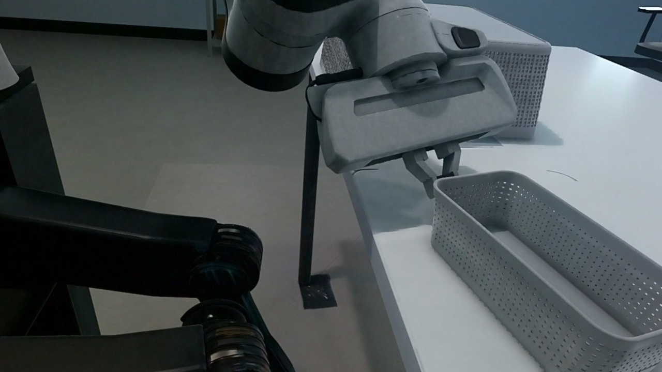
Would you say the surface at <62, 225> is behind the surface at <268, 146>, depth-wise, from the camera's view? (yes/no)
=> no
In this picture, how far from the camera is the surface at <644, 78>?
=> The depth is 39.5 in.
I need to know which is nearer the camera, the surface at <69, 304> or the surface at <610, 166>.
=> Looks like the surface at <610, 166>.
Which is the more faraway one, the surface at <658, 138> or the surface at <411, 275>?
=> The surface at <658, 138> is further.
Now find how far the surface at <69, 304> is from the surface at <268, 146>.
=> My estimate is 57.5 in.
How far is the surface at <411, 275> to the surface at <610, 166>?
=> 14.9 in or so.
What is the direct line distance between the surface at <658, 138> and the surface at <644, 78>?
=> About 16.9 in, straight-line.
